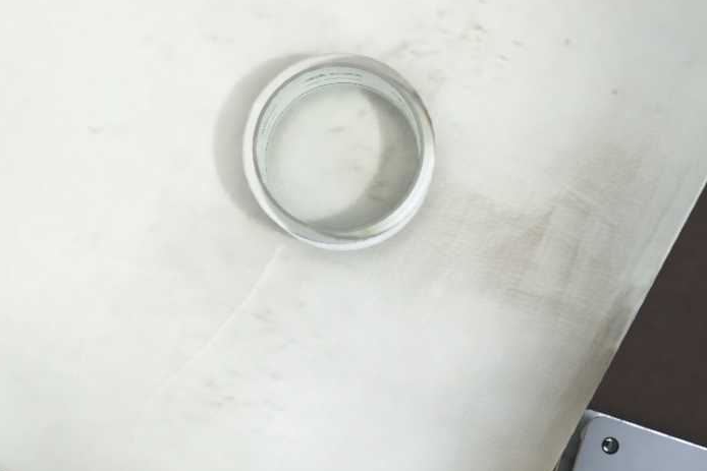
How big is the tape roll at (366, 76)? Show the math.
Actual size ≈ 9.2 cm
Edges: (338, 52), (338, 249)
Size in pixels = 249 - 52 = 197 px
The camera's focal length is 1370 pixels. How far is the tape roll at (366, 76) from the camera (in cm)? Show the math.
Distance = focal length × actual size / size in pixels = 1370 × 9.2 / 197 = 64.0 cm
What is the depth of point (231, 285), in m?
0.681
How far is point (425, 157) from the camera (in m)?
0.631
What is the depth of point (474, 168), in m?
0.678
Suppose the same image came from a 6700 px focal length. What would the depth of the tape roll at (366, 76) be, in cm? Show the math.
Distance = focal length × actual size / size in pixels = 6700 × 9.2 / 197 = 312.9 cm
